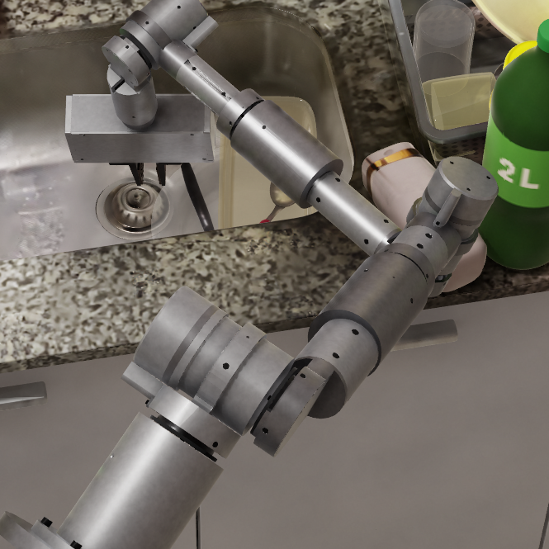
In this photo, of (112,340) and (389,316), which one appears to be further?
(112,340)

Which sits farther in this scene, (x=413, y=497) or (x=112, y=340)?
(x=413, y=497)

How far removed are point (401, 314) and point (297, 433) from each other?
0.629 meters

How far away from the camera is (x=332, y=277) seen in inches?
96.53

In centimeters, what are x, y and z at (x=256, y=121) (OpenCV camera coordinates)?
(-1.7, -14.4, 230.1)

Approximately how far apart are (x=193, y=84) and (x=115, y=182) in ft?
1.395

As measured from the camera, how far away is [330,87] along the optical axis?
2637 millimetres

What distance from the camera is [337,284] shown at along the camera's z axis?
8.030ft

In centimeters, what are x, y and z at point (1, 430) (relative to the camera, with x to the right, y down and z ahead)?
(-28.3, 16.2, 254.6)

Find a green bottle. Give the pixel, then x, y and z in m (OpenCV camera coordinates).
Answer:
[546, 128], at (0.252, -0.136, 2.259)

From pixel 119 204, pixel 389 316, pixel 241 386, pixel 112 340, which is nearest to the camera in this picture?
pixel 241 386

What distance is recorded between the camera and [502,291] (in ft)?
8.053

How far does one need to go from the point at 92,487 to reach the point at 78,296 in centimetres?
53.9

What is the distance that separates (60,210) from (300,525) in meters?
0.466

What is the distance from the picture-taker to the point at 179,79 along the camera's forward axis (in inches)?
92.68

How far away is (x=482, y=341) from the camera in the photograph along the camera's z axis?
2.580m

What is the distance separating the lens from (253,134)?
2300mm

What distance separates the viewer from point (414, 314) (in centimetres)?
208.7
